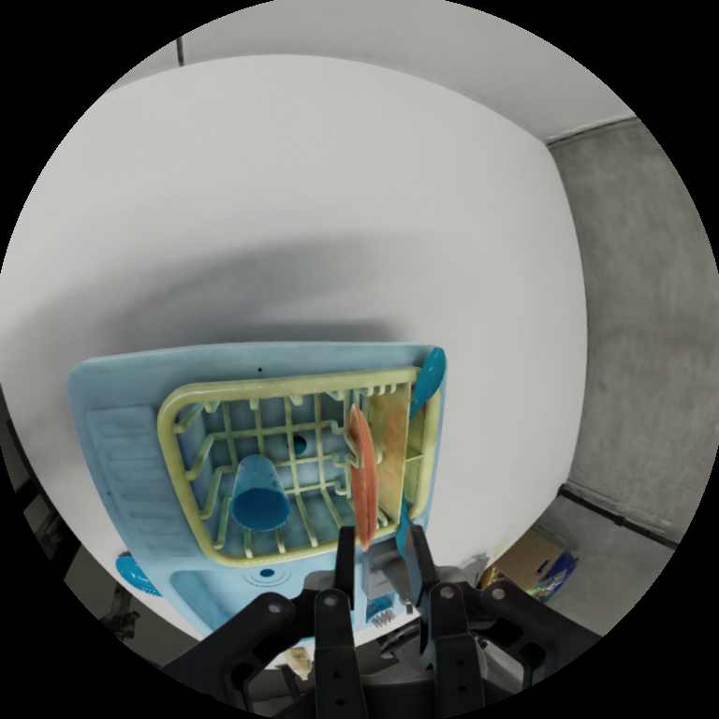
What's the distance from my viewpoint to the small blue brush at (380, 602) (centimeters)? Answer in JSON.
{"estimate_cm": 21.6}
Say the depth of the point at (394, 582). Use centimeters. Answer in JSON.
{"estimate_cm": 15.2}
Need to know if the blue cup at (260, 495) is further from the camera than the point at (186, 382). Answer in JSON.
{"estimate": true}
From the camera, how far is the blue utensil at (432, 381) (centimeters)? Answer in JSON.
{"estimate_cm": 16.2}
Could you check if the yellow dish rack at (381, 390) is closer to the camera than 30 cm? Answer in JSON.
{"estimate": true}
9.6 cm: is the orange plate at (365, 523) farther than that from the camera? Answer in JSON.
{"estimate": true}
